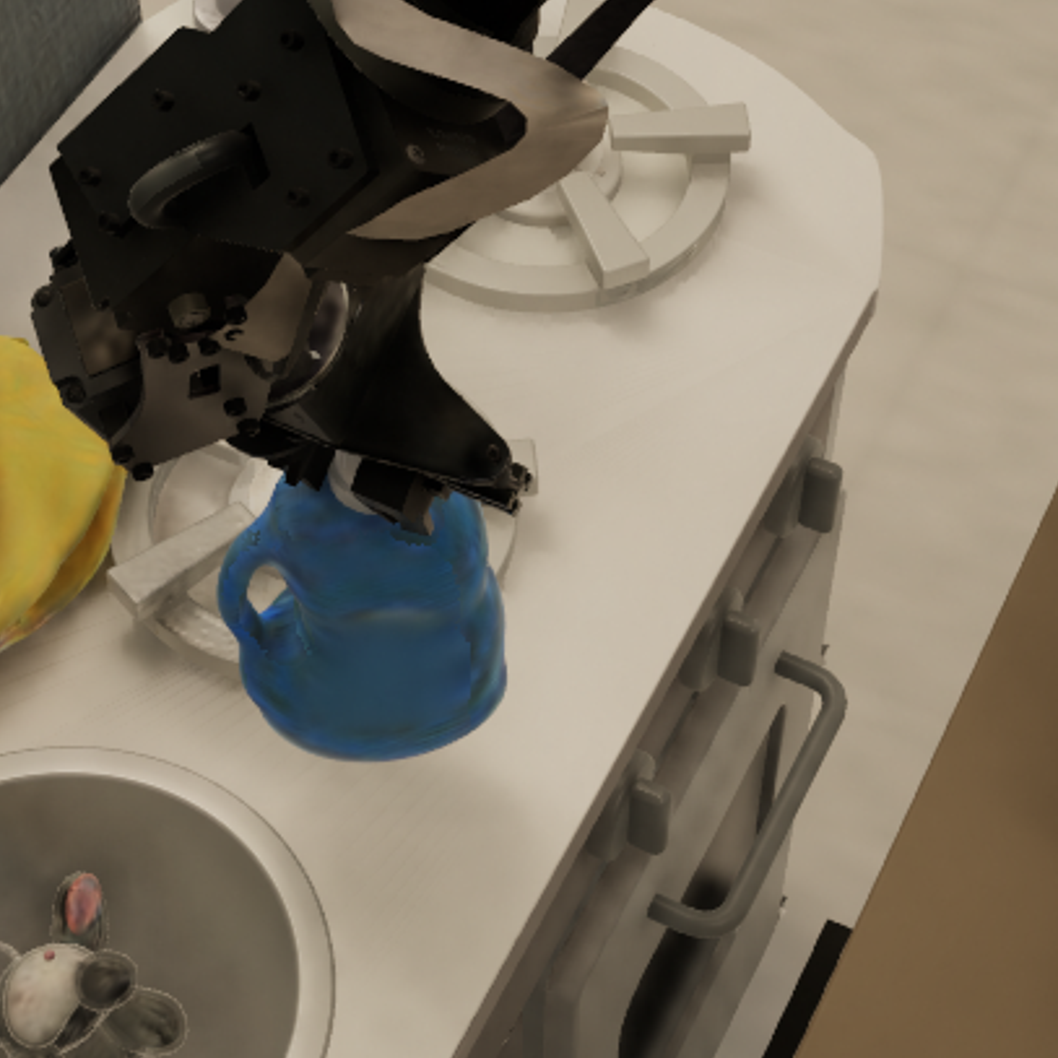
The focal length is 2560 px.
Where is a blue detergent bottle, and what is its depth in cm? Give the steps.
Pixel: (378, 671)
Endpoints: (220, 618), (504, 618)
Size in pixels = 504 - 220 = 284 px
Physical size ≈ 7.5 cm
Depth = focal length * physical size / size in pixels = 2560 * 7.5 / 284 = 67.6 cm
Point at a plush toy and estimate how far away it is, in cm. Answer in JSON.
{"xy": [84, 999], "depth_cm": 71.6}
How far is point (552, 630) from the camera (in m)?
0.781
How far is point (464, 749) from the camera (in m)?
0.755
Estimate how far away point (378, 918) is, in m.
0.720
